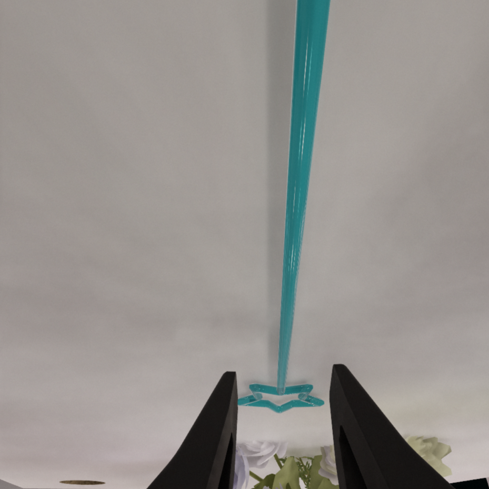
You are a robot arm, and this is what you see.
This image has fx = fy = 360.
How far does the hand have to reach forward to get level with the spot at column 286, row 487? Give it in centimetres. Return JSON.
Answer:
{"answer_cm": 8.7}
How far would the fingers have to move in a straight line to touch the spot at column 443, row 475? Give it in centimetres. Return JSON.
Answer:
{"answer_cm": 22.5}
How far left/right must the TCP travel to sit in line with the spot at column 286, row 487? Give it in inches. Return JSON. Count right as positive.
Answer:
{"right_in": 0.4}
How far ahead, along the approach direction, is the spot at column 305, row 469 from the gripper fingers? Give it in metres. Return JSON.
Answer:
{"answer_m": 0.114}
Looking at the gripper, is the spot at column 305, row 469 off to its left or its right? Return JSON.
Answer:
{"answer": "right"}
